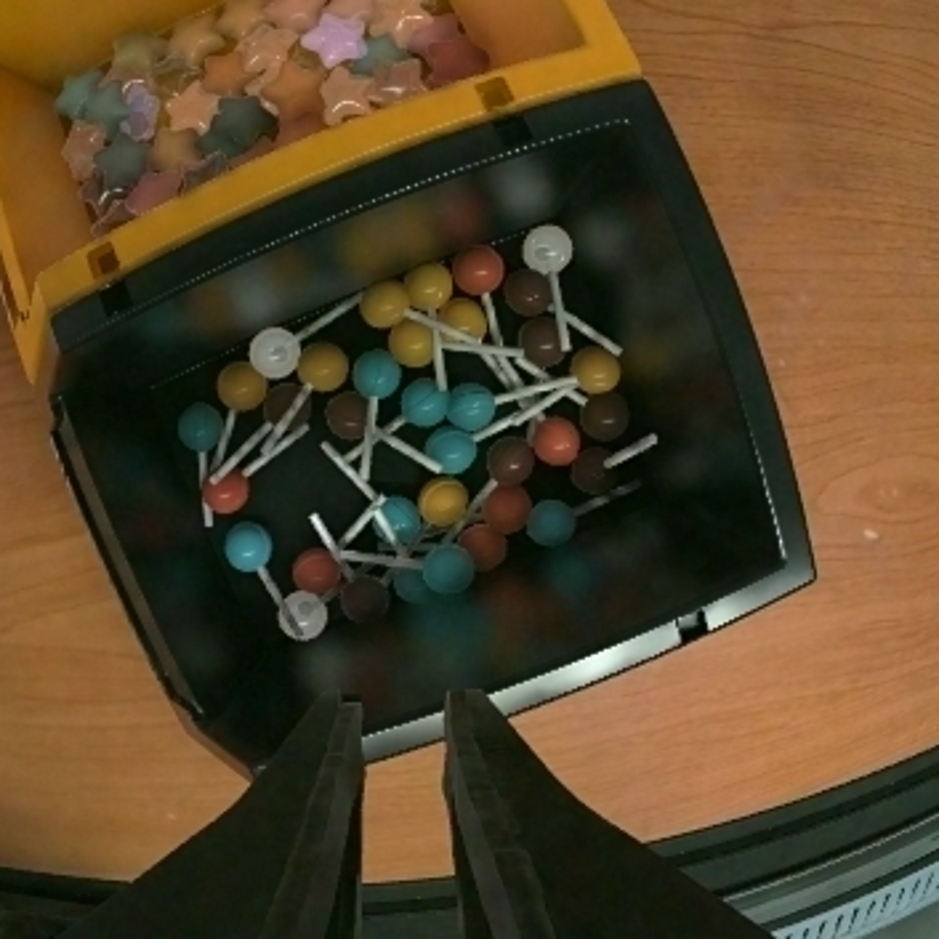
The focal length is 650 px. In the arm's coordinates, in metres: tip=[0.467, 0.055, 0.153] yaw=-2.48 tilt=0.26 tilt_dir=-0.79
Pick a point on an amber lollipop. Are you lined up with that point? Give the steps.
Amber lollipop: pixel (320, 371)
Going straight down, the gripper lands at: (410, 567)
Offset right in the image ~ -0.024 m
Offset up in the image ~ 0.058 m
Image right, in the arm's axes = (cos(yaw), sin(yaw)) = (cos(-2.48), sin(-2.48)) = (-0.789, -0.614)
Image up, in the arm's axes = (-sin(yaw), cos(yaw)) = (0.614, -0.789)
Move = offset right * image right + offset up * image up = -0.024 * (-0.789, -0.614) + 0.058 * (0.614, -0.789) = (0.055, -0.031) m
Goal = tip + move = (0.467, 0.055) + (0.055, -0.031) = (0.522, 0.024) m
Distance to move = sqrt(0.055**2 + (-0.031)**2) = 0.063 m
Lined up (within 0.02 m)? 0.063 >= 0.02, so no
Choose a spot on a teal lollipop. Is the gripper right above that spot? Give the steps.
Teal lollipop: pixel (248, 543)
Going straight down, the gripper lands at: (410, 567)
Offset right in the image ~ -0.049 m
Offset up in the image ~ 0.007 m
Image right, in the arm's axes = (cos(yaw), sin(yaw)) = (cos(-2.48), sin(-2.48)) = (-0.789, -0.614)
Image up, in the arm's axes = (-sin(yaw), cos(yaw)) = (0.614, -0.789)
Move = offset right * image right + offset up * image up = -0.049 * (-0.789, -0.614) + 0.007 * (0.614, -0.789) = (0.043, 0.025) m
Goal = tip + move = (0.467, 0.055) + (0.043, 0.025) = (0.510, 0.080) m
Distance to move = sqrt(0.043**2 + 0.025**2) = 0.050 m
Lined up (within 0.02 m)? 0.050 >= 0.02, so no
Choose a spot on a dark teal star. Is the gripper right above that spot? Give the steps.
Dark teal star: pixel (232, 113)
Going straight down, the gripper lands at: (410, 567)
Offset right in the image ~ -0.050 m
Offset up in the image ~ 0.141 m
Image right, in the arm's axes = (cos(yaw), sin(yaw)) = (cos(-2.48), sin(-2.48)) = (-0.789, -0.614)
Image up, in the arm's axes = (-sin(yaw), cos(yaw)) = (0.614, -0.789)
Move = offset right * image right + offset up * image up = -0.050 * (-0.789, -0.614) + 0.141 * (0.614, -0.789) = (0.126, -0.081) m
Goal = tip + move = (0.467, 0.055) + (0.126, -0.081) = (0.593, -0.026) m
Distance to move = sqrt(0.126**2 + (-0.081)**2) = 0.150 m
Lined up (within 0.02 m)? 0.150 >= 0.02, so no
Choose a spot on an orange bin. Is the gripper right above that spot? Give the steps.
Orange bin: pixel (67, 6)
Going straight down, the gripper lands at: (410, 567)
Offset right in the image ~ -0.100 m
Offset up in the image ~ 0.181 m
Image right, in the arm's axes = (cos(yaw), sin(yaw)) = (cos(-2.48), sin(-2.48)) = (-0.789, -0.614)
Image up, in the arm's axes = (-sin(yaw), cos(yaw)) = (0.614, -0.789)
Move = offset right * image right + offset up * image up = -0.100 * (-0.789, -0.614) + 0.181 * (0.614, -0.789) = (0.190, -0.081) m
Goal = tip + move = (0.467, 0.055) + (0.190, -0.081) = (0.657, -0.026) m
Distance to move = sqrt(0.190**2 + (-0.081)**2) = 0.207 m
Lined up (within 0.02 m)? 0.207 >= 0.02, so no
